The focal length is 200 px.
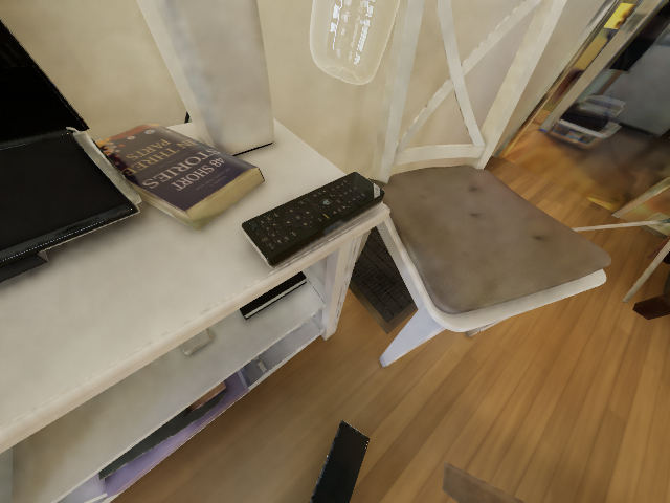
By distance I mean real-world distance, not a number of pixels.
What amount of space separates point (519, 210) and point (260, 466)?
96.0 cm

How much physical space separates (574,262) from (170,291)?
27.07 inches

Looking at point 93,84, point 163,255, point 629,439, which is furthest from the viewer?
point 629,439

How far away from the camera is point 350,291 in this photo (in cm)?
88.4

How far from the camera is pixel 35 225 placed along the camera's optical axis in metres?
0.160

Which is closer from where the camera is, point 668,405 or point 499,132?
point 499,132

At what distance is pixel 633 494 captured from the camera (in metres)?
0.578

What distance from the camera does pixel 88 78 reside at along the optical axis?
11.44 inches

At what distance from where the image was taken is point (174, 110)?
0.366m

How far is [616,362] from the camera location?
0.792 meters

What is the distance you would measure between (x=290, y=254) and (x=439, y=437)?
0.790 m

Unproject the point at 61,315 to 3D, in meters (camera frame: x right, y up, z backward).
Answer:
(-0.217, -0.051, -0.162)

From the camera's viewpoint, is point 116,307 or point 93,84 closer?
point 116,307

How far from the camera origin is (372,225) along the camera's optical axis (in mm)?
261

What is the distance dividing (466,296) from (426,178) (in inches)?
13.91

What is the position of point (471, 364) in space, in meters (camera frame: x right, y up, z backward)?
(0.501, -0.413, -0.748)

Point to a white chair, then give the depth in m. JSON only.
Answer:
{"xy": [519, 67], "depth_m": 0.473}

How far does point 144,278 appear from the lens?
18.5 centimetres

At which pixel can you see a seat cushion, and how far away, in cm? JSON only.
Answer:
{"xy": [448, 233], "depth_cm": 44.8}

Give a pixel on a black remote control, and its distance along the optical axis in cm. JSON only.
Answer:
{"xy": [352, 192], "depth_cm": 23.9}
